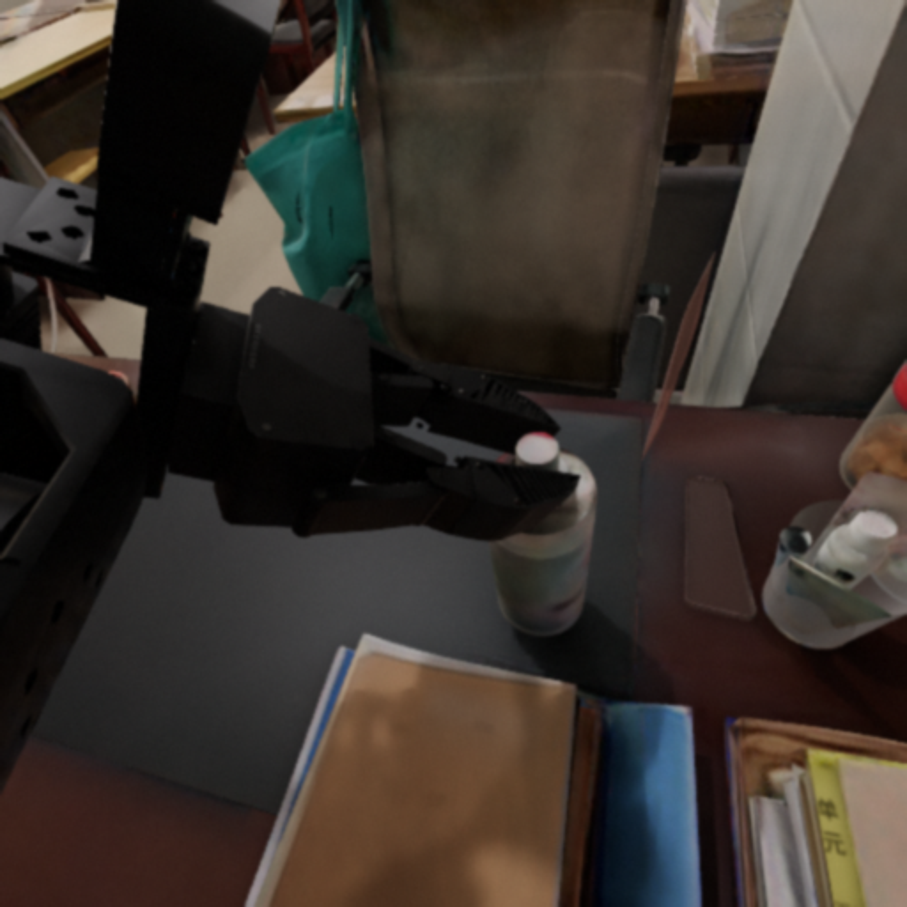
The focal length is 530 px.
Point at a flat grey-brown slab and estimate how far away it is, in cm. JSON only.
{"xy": [711, 511], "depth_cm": 43.0}
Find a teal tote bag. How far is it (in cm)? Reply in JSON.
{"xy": [316, 202], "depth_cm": 87.5}
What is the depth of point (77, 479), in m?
0.126
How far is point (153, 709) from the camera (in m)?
0.396
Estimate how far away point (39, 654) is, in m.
0.119
